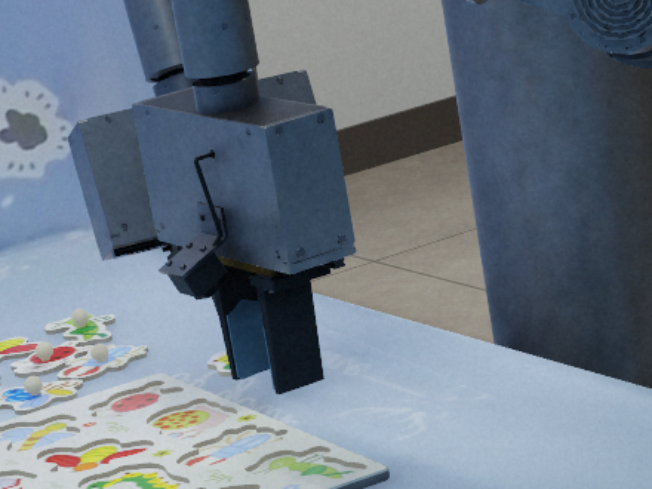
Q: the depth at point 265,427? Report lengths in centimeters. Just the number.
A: 178
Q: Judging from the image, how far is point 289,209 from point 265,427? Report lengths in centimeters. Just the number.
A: 24
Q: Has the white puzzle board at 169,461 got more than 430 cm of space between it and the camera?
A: Nope.
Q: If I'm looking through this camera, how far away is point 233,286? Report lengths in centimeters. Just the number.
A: 168
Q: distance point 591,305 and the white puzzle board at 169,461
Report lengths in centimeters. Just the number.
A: 37
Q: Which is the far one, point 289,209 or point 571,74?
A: point 571,74
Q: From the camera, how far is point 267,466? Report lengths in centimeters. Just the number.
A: 172
